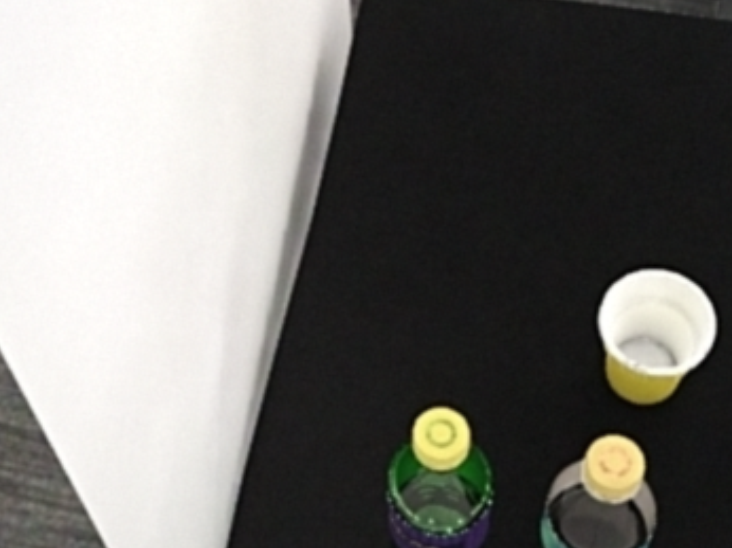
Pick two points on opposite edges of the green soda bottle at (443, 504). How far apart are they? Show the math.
Actual span: about 5.9 cm
Edge pixels: (387, 504), (490, 504)
Span in the image = 490 - 387 = 103 px
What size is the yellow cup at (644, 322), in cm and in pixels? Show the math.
Actual span: about 7.3 cm
Edge pixels: (600, 322), (714, 322)
Span in the image = 714 - 600 = 114 px
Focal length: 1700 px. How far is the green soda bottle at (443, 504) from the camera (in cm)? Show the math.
Depth = focal length * actual span / span in the image = 1700 * 5.9 / 103 = 97.4 cm
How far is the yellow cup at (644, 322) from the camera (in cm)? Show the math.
Depth = focal length * actual span / span in the image = 1700 * 7.3 / 114 = 108.9 cm
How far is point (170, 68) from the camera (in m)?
0.83
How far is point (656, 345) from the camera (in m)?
1.19
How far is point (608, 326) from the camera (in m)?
1.14
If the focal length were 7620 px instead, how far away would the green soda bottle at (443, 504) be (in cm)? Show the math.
Depth = focal length * actual span / span in the image = 7620 * 5.9 / 103 = 436.5 cm
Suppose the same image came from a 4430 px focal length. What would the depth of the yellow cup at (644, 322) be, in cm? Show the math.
Depth = focal length * actual span / span in the image = 4430 * 7.3 / 114 = 283.7 cm
